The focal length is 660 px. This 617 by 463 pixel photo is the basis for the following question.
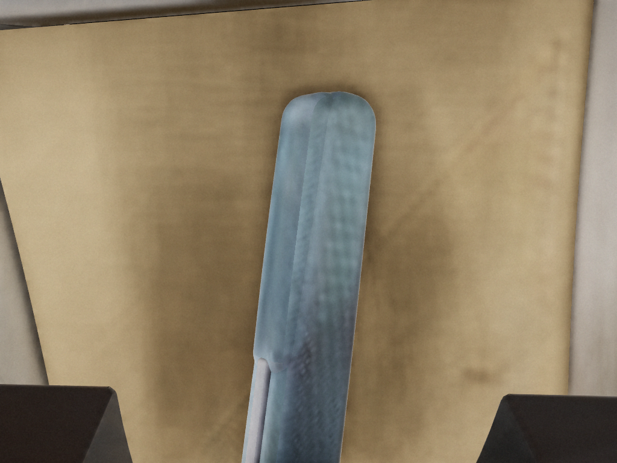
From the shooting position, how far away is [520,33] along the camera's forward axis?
0.495ft

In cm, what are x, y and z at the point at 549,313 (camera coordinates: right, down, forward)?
(6.4, 2.2, 17.6)

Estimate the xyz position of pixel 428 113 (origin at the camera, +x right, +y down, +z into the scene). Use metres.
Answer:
(0.029, -0.028, 0.158)

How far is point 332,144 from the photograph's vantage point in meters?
0.138

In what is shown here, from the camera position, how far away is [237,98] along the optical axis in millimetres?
157

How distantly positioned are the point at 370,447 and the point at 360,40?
0.112m

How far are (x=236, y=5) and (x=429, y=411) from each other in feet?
0.400

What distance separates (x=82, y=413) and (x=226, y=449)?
0.150 metres

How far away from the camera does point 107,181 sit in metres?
0.165

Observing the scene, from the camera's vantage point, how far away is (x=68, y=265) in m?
0.174

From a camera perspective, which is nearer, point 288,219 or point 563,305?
point 288,219

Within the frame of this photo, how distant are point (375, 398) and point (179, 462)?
6.0 cm

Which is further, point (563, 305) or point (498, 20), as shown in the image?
point (563, 305)

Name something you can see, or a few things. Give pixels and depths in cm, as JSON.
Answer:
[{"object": "knife", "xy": [313, 307], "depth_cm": 13.8}]

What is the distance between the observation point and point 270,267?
14.0cm

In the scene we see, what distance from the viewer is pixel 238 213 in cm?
16.8

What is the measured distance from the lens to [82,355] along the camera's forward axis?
18.2cm
